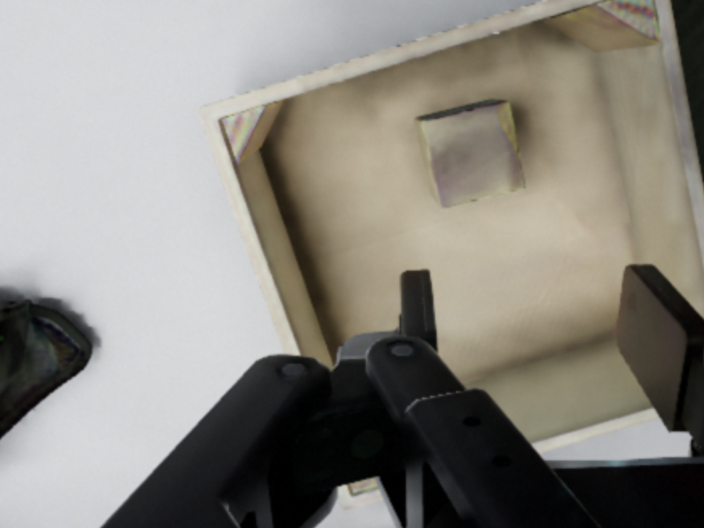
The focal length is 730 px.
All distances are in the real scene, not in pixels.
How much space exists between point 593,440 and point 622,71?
0.487 ft

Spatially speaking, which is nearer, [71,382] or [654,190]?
[654,190]

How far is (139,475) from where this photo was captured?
295 mm

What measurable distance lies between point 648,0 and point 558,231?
9.3 centimetres

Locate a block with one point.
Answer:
(480, 137)

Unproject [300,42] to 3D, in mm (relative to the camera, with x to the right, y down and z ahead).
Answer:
(-18, -77, 255)

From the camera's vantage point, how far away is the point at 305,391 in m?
0.113

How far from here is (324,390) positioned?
11.7cm

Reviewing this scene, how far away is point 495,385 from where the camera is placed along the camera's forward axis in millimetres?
271

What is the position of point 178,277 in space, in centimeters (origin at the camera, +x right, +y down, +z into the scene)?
(-6.5, 0.5, 27.6)

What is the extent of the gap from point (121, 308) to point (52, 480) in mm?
79

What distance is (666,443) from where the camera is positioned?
293 mm

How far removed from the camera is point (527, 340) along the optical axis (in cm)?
27.6

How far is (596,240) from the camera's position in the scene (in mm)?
267

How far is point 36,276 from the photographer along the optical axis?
275 millimetres

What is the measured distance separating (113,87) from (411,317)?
168 millimetres

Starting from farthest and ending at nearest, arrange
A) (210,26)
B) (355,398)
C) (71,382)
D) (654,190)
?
(71,382) → (210,26) → (654,190) → (355,398)

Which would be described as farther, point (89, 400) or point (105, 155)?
point (89, 400)
